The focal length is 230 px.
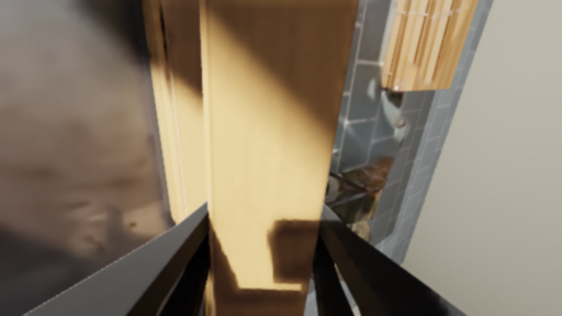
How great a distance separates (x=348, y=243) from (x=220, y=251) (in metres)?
0.055

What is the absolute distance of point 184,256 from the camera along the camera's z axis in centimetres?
7.1

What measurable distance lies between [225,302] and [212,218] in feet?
0.156

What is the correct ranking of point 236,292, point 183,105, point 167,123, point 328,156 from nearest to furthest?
point 328,156 < point 236,292 < point 183,105 < point 167,123

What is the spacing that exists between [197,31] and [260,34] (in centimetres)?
14.1

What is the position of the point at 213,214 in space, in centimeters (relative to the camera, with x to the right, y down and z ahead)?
(-2.7, 2.2, 9.1)

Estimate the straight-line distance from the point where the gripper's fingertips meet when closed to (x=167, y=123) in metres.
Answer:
0.176

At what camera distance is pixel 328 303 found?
0.288 ft

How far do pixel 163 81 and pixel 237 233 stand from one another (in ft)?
0.616

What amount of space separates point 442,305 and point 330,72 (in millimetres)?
66

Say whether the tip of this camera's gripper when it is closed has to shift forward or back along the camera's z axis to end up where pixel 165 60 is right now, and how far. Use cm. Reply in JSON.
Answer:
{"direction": "forward", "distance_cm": 8.3}

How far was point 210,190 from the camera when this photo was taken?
0.287 ft

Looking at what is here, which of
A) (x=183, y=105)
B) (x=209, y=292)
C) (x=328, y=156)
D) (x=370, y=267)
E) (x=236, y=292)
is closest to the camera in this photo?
(x=370, y=267)

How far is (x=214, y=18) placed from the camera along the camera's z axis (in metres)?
0.066

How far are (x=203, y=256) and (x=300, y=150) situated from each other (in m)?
0.061

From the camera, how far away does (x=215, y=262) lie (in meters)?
0.100

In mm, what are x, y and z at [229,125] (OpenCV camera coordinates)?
(-17, -11, 77)

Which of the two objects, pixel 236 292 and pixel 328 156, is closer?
pixel 328 156

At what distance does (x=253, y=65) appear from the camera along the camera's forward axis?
0.071m

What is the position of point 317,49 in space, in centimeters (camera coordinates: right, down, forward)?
(1.1, -3.3, 7.0)

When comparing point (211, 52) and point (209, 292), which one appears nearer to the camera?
point (211, 52)

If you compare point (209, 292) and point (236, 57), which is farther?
point (209, 292)

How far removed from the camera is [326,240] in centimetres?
8.6

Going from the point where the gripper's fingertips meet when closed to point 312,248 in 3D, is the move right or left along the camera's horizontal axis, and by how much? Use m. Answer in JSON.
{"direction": "right", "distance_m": 0.021}

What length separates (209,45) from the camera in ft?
0.224

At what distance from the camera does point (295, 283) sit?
106 millimetres

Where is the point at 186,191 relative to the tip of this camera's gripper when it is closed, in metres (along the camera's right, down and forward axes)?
(-0.091, 0.010, 0.122)
